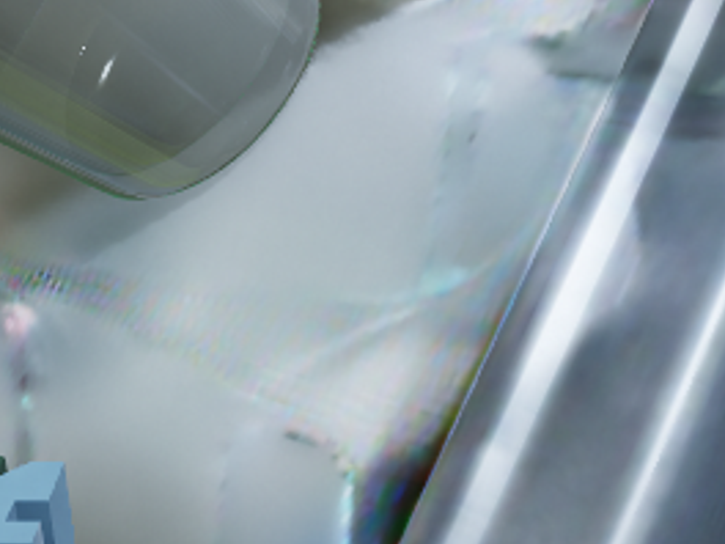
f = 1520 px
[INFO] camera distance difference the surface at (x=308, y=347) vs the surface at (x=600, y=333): 0.037 m
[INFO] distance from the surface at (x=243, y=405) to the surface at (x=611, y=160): 0.075 m
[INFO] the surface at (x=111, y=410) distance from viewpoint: 0.276 m
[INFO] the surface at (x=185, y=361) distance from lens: 0.270 m
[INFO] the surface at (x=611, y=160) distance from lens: 0.224 m
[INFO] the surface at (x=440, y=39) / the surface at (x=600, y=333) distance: 0.076 m
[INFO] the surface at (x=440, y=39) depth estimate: 0.269 m
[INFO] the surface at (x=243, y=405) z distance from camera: 0.255 m
